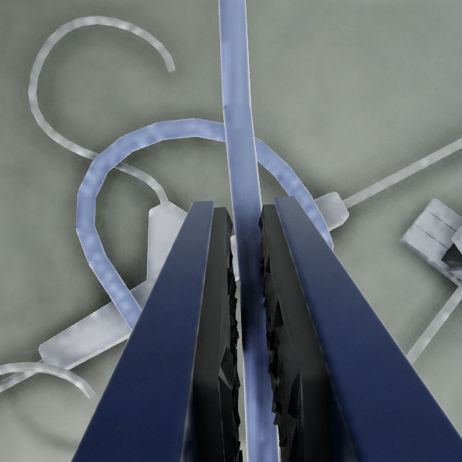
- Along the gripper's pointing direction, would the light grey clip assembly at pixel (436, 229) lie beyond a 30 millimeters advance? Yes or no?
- Yes
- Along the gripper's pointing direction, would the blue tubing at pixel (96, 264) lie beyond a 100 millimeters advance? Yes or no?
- No
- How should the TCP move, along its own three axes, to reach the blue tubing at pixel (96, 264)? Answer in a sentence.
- The fingertips will meet the blue tubing at pixel (96, 264) after a gripper-frame move of 40 millimeters to the left, 17 millimeters down and 47 millimeters forward.
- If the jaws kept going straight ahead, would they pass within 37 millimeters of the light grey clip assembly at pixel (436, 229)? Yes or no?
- No
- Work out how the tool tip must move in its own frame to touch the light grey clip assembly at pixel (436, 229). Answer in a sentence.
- It's 62 millimeters to the right, 14 millimeters down and 69 millimeters forward in the gripper's frame.
